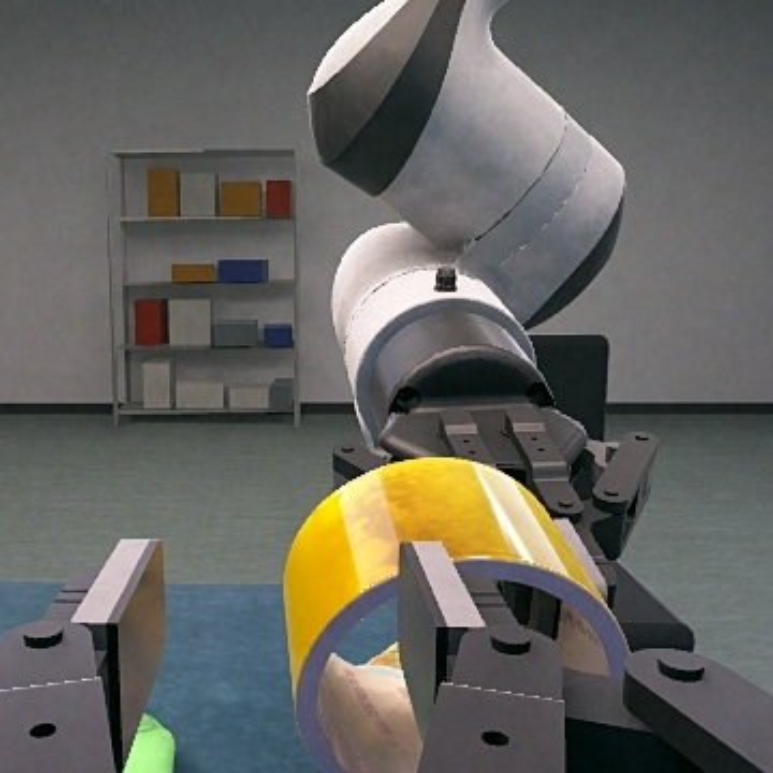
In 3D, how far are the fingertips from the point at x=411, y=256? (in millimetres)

~356 millimetres.

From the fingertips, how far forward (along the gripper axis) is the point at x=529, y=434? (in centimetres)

~18.9 centimetres.

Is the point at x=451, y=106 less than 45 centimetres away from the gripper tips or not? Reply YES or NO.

YES.

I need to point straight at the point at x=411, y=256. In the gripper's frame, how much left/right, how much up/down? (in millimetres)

65 millimetres to the right and 52 millimetres up.

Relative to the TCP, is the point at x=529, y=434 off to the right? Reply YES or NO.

YES.

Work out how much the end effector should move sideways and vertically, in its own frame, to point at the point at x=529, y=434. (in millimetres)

92 millimetres to the right and 12 millimetres down.

